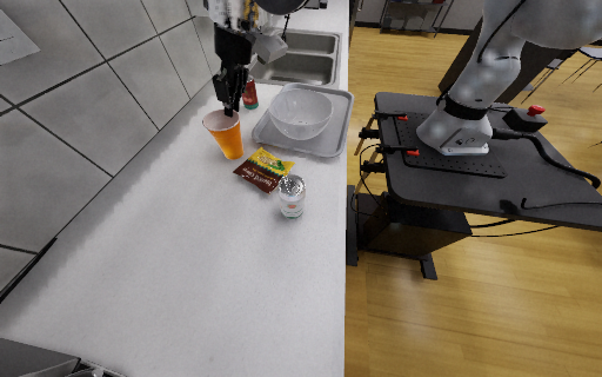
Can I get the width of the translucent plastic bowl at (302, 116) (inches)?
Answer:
7.8 in
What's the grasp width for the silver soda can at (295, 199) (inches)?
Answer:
2.1 in
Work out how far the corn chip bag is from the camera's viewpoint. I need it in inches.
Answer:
18.5 in
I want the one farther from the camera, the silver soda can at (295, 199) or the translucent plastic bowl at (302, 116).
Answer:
the translucent plastic bowl
